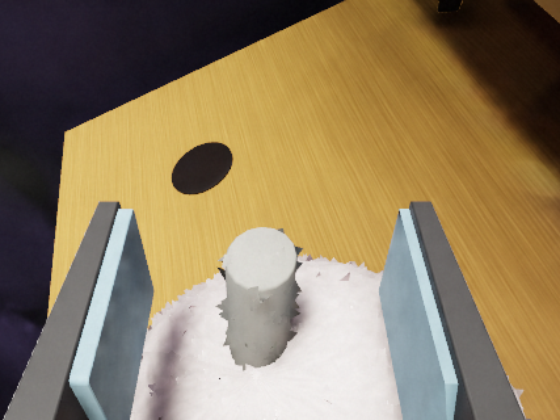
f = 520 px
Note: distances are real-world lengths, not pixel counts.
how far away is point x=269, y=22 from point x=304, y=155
As the crow flies, point x=304, y=155 to point x=269, y=22 is 25.4 centimeters.
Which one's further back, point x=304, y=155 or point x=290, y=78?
Given point x=304, y=155 and point x=290, y=78, the farther one from the lens is point x=290, y=78.
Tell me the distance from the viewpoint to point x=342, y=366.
Point x=342, y=366 appears at a camera distance of 12.0 centimeters.
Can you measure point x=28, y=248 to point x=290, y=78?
The 3D distance between point x=28, y=248 and point x=290, y=78 comes to 47.4 centimeters.
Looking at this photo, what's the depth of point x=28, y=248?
The range from the camera to point x=28, y=248 is 72.3 centimeters.
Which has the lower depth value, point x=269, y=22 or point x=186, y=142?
In the depth comparison of point x=269, y=22 and point x=186, y=142, the closer one is point x=186, y=142.
